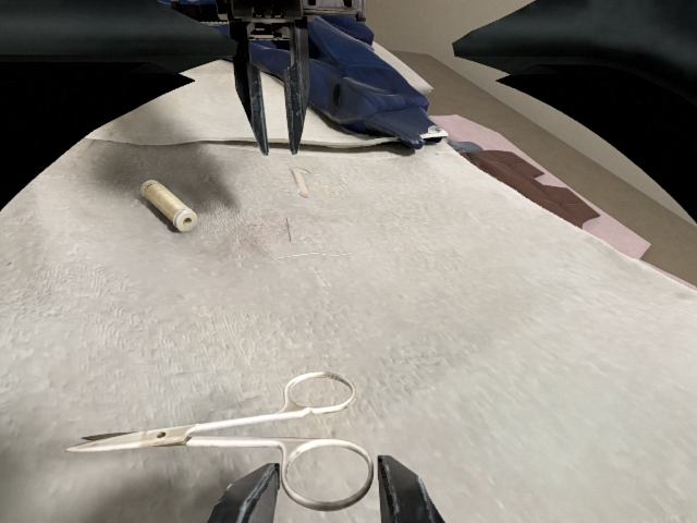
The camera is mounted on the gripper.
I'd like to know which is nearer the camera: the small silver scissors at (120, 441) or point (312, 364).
For the small silver scissors at (120, 441) versus point (312, 364), closer to the camera is the small silver scissors at (120, 441).
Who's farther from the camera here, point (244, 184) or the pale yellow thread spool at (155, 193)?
Of point (244, 184) and the pale yellow thread spool at (155, 193), the one farther from the camera is point (244, 184).
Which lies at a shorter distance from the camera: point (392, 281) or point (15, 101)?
Between point (392, 281) and point (15, 101), the one closer to the camera is point (15, 101).
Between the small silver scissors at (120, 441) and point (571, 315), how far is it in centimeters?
The distance from point (571, 315) to the small silver scissors at (120, 441) is 29.1 cm.
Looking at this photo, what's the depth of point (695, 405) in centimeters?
Seen from the camera, point (695, 405) lies at a depth of 21.9 cm.
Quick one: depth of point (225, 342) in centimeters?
From where the picture was taken, point (225, 342) is about 21.7 cm away.
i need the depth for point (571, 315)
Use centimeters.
Relative to the camera, point (571, 315) sits at a depth of 27.7 cm.
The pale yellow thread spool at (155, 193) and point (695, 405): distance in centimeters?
Point (695, 405) lies at a distance from the pale yellow thread spool at (155, 193) of about 39.4 cm.
